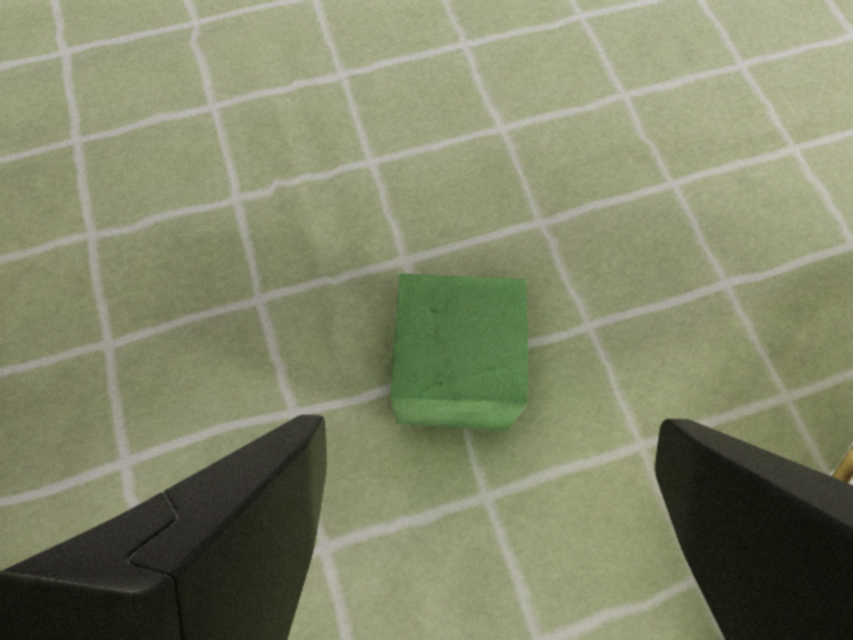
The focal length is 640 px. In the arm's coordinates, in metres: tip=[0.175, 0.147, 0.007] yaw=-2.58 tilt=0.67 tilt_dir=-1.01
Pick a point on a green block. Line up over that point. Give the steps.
Green block: pixel (445, 356)
Spot straight below the gripper: (462, 494)
Offset right in the image ≈ -0.006 m
Offset up in the image ≈ 0.030 m
Image right, in the arm's axes = (cos(yaw), sin(yaw)) = (cos(-2.58), sin(-2.58)) = (-0.846, -0.533)
Image up, in the arm's axes = (-sin(yaw), cos(yaw)) = (0.533, -0.846)
Move = offset right × image right + offset up × image up = -0.006 × (-0.846, -0.533) + 0.030 × (0.533, -0.846) = (0.021, -0.022) m
Goal = tip + move = (0.175, 0.147) + (0.021, -0.022) = (0.196, 0.125) m
Distance to move = √(0.021² + (-0.022)²) = 0.030 m
Lined up before the move (within 0.02 m)? 0.030 ≥ 0.02, so no
